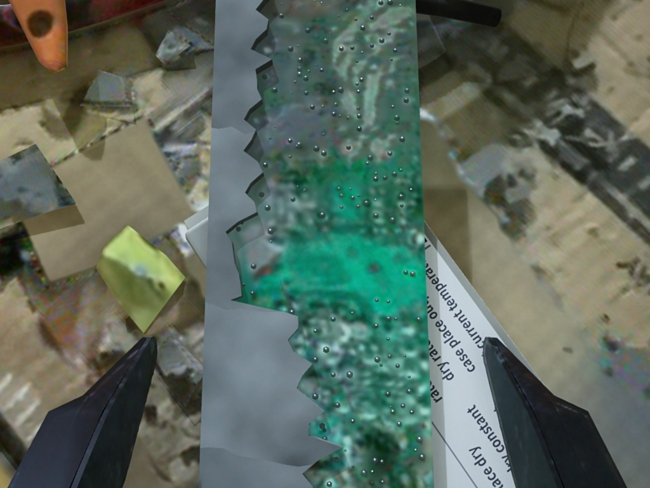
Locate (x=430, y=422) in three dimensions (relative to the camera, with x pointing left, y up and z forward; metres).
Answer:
(-0.029, -0.048, 0.164)

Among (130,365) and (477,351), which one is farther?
(477,351)

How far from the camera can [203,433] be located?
6.29 inches

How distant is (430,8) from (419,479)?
0.508ft

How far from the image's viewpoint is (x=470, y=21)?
22.1cm

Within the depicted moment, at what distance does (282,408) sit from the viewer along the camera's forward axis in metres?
0.161

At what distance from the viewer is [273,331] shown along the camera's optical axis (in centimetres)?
16.5

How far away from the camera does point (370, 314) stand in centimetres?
17.0

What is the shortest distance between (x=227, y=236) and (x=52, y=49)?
0.097 meters

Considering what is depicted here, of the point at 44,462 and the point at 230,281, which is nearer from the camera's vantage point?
the point at 44,462

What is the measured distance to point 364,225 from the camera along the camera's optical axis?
6.89 inches

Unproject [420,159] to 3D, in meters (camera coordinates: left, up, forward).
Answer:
(-0.028, 0.025, 0.179)

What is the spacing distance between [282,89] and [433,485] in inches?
4.76

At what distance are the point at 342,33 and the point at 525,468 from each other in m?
0.133

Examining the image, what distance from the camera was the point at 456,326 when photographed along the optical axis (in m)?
0.178

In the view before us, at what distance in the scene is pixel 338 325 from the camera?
6.66 inches

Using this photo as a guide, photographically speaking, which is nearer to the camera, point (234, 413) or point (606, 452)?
point (606, 452)

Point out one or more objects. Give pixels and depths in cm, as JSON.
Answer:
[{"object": "grey jagged strip", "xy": [252, 358], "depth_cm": 16.4}, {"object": "grey flake", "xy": [99, 91], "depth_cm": 21.8}, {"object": "orange handled paintbrush", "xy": [52, 42], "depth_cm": 20.5}, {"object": "yellow green scrap", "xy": [144, 281], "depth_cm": 20.4}]
